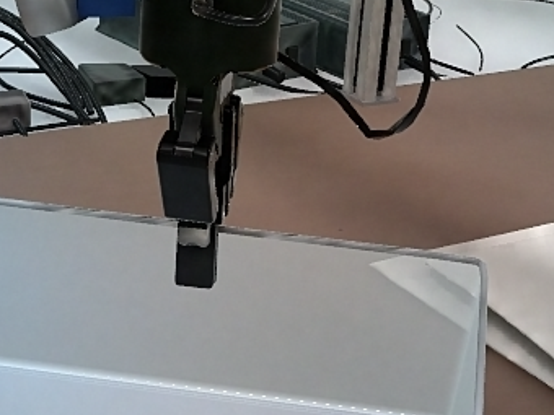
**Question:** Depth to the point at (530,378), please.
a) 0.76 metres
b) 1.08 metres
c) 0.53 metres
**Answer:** b)

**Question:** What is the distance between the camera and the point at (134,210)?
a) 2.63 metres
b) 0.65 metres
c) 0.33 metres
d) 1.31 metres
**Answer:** d)

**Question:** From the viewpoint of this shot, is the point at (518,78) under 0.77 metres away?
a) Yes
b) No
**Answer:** b)

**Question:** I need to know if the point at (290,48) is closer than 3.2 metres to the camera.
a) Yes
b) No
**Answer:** a)

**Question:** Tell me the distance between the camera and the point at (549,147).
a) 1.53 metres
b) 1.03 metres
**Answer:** a)

